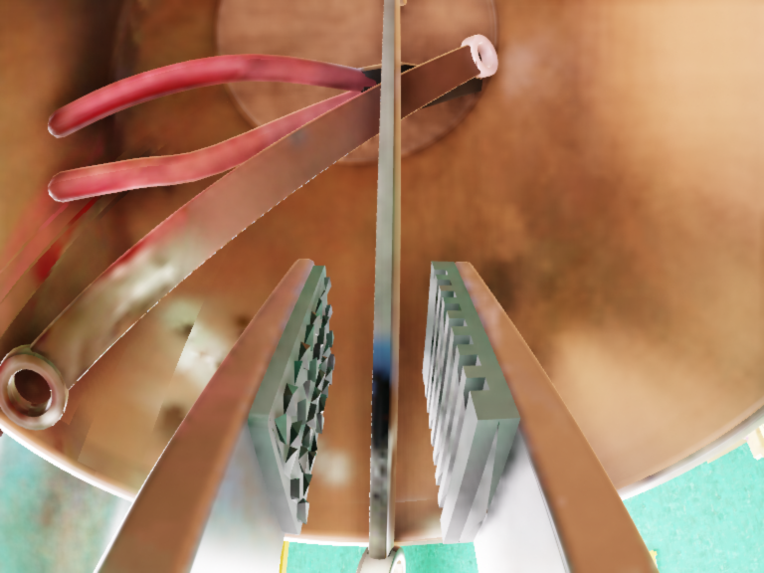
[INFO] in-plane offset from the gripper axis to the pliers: 3 centimeters to the left, 5 centimeters up
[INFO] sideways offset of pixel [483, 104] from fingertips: 4 centimeters to the right
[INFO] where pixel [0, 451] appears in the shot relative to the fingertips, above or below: below
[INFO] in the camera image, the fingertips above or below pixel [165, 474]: above
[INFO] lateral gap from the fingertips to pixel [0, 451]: 23 centimeters to the left
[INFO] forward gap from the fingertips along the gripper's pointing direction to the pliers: 3 centimeters
